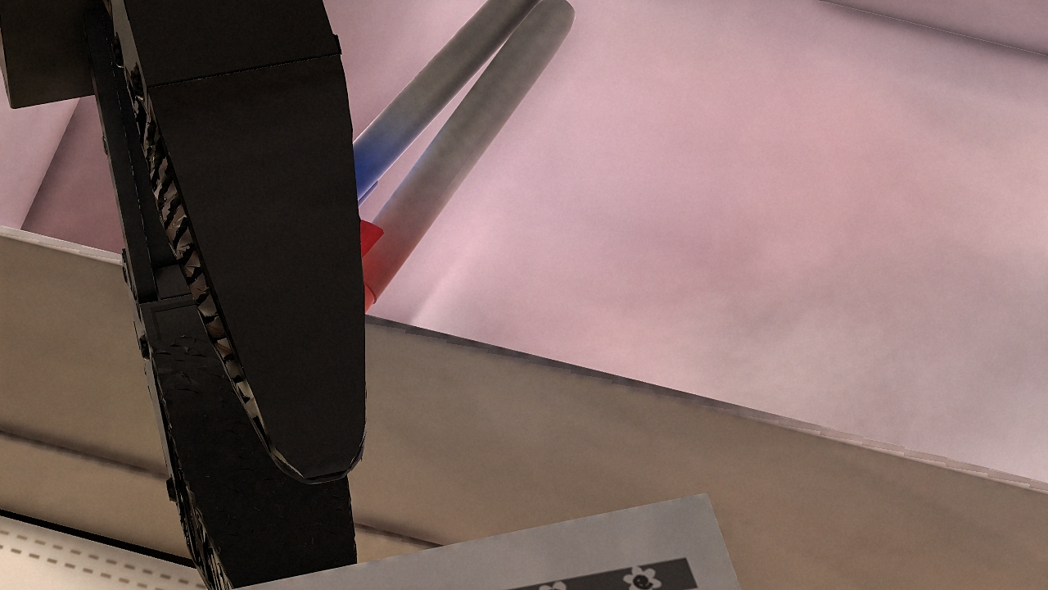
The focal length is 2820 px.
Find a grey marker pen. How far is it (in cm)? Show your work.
Pixel: (484, 111)
Edges: (439, 130), (479, 159)
Size in the image = √((479 − 439)² + (159 − 130)²) = 49 px
Physical size ≈ 1.2 cm
Depth = focal length × physical size / size in the image = 2820 × 1.2 / 49 = 69.1 cm
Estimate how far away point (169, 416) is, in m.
0.457
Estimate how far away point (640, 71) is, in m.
0.695
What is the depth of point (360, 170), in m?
0.656
